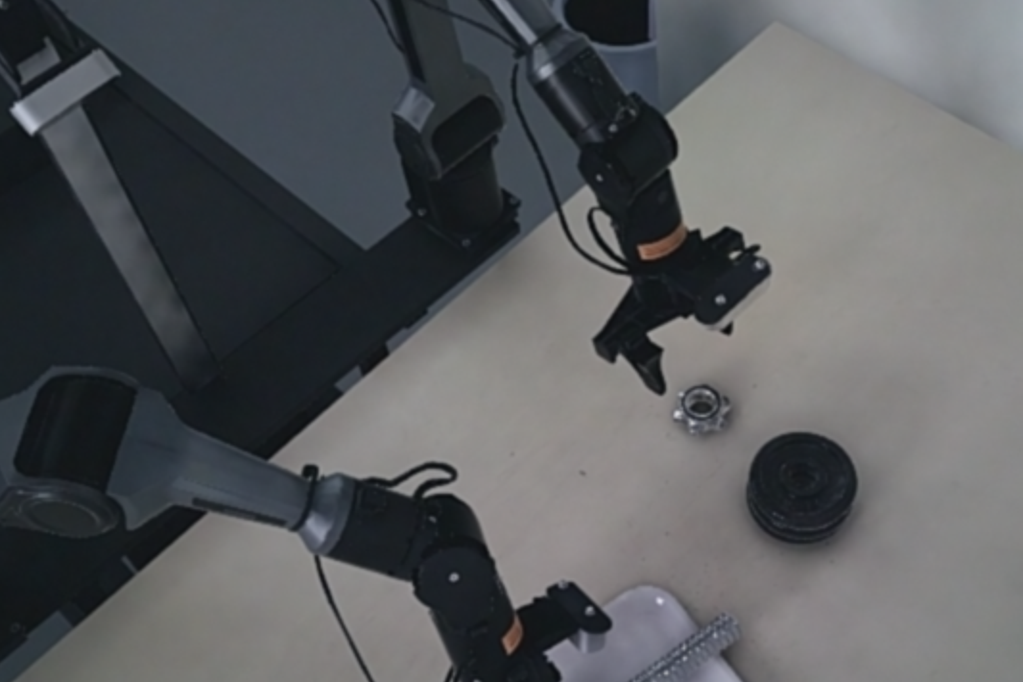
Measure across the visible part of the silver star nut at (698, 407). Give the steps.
Actual size ≈ 5.2 cm
Opposite edges: (680, 392), (722, 428)
Size in the image = √((722 - 680)² + (428 - 392)²) = 55 px
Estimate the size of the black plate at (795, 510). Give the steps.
Actual size ≈ 9.3 cm
Opposite edges: (749, 481), (857, 481)
Size in the image = 857 - 749 = 108 px
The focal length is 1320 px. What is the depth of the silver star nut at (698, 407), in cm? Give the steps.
Distance = focal length · actual size / size in the image = 1320 · 5.2 / 55 = 124.8 cm
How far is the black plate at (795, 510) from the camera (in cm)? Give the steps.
Distance = focal length · actual size / size in the image = 1320 · 9.3 / 108 = 113.7 cm
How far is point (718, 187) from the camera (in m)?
1.422
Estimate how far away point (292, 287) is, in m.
1.364
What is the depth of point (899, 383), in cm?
125.7
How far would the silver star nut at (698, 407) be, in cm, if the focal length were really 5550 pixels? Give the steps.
Distance = focal length · actual size / size in the image = 5550 · 5.2 / 55 = 524.7 cm
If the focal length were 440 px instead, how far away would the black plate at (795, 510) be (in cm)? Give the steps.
Distance = focal length · actual size / size in the image = 440 · 9.3 / 108 = 37.9 cm
